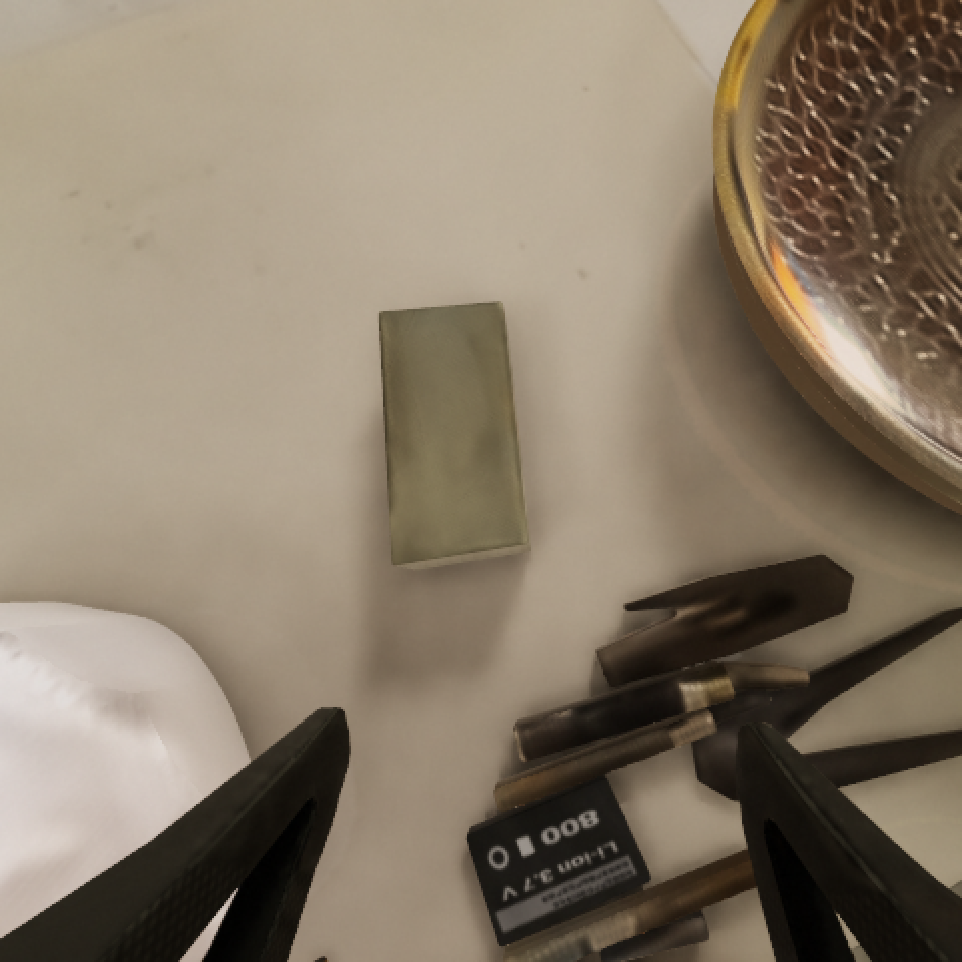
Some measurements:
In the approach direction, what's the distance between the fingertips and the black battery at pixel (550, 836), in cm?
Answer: Close to 3.6 centimeters.
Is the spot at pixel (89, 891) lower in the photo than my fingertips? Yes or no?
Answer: Yes.
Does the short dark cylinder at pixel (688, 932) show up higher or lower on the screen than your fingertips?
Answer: The short dark cylinder at pixel (688, 932) is lower in the image.
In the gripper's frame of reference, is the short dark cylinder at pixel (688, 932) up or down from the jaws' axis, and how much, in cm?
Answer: The gripper should go 11.9 centimeters down.
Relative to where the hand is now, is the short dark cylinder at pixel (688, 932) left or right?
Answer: Confirmed: right.
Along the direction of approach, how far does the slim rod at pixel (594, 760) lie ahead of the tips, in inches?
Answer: Close to 1.9 inches.
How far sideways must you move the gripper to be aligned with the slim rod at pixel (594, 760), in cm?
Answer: Estimate: 1.9 centimeters right.
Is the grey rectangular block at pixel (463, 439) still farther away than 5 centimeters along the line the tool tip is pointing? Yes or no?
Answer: Yes.
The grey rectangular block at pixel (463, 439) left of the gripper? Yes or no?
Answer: Yes.
